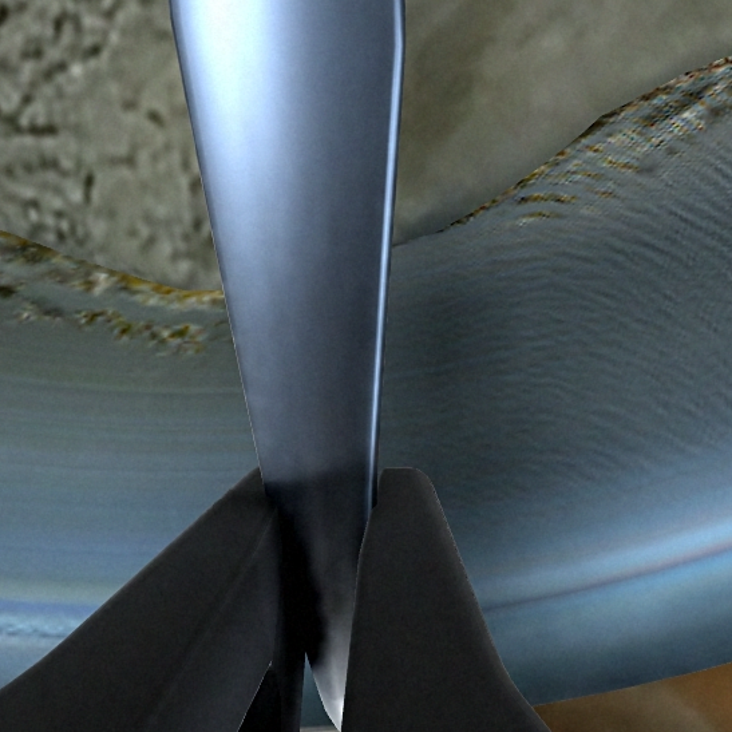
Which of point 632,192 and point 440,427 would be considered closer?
point 440,427

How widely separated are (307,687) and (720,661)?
0.049 m

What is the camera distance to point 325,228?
76 mm

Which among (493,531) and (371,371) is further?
(493,531)

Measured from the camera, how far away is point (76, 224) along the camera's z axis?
0.749ft

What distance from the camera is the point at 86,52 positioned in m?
0.228

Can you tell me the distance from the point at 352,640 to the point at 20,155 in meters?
0.180

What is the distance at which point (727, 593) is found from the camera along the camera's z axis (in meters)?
0.144

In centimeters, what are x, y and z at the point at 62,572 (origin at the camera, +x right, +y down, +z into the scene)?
(-3.8, 2.6, 17.1)

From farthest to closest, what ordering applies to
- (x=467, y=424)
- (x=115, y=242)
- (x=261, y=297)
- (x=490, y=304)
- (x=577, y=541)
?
(x=115, y=242)
(x=490, y=304)
(x=467, y=424)
(x=577, y=541)
(x=261, y=297)

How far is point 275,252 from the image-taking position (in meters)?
0.078

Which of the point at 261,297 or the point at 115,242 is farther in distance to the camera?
the point at 115,242

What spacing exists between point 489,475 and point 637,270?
0.142ft

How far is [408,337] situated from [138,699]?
0.141 metres

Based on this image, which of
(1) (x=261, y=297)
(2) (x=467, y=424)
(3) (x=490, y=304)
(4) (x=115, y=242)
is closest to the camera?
(1) (x=261, y=297)

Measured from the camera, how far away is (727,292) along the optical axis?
0.586ft

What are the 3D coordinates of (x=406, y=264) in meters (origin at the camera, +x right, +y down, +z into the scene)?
(0.007, -0.016, 0.217)

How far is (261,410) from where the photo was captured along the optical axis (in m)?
0.085

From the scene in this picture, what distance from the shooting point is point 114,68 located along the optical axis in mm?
226

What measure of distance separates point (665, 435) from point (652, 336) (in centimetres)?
2.1

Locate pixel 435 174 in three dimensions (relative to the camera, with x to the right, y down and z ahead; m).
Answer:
(0.012, -0.032, 0.221)

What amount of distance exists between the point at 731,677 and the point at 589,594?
234 millimetres

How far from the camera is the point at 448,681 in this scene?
0.204 feet
